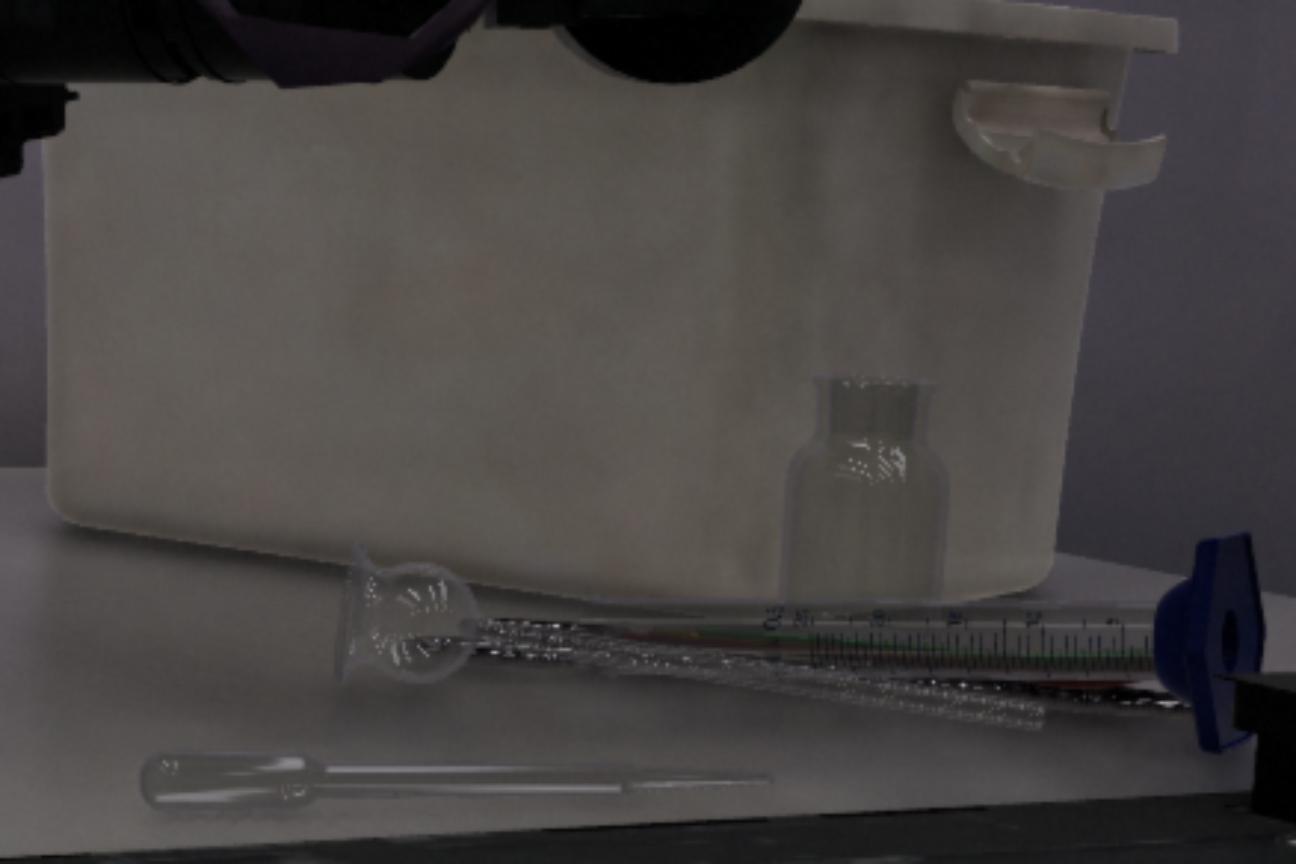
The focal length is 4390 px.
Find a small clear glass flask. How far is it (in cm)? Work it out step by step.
Location: (877, 436)
Edges: (784, 485), (949, 485)
Size in the image = 949 - 784 = 165 px
True size ~ 4.4 cm
Depth = focal length * true size / size in the image = 4390 * 4.4 / 165 = 117.1 cm
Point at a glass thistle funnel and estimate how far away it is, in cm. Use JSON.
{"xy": [436, 608], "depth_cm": 105.7}
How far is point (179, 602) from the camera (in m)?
1.217
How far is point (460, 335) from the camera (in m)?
1.281
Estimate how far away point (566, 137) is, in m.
1.250
